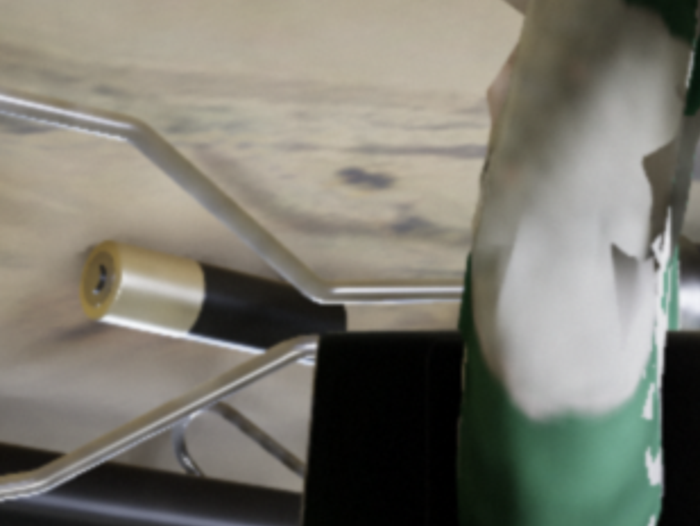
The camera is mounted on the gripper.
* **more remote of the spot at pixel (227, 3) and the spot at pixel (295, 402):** spot at pixel (295, 402)
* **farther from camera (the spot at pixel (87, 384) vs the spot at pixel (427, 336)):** spot at pixel (87, 384)
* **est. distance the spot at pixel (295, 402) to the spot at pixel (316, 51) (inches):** 5
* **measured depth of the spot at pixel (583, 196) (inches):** 3
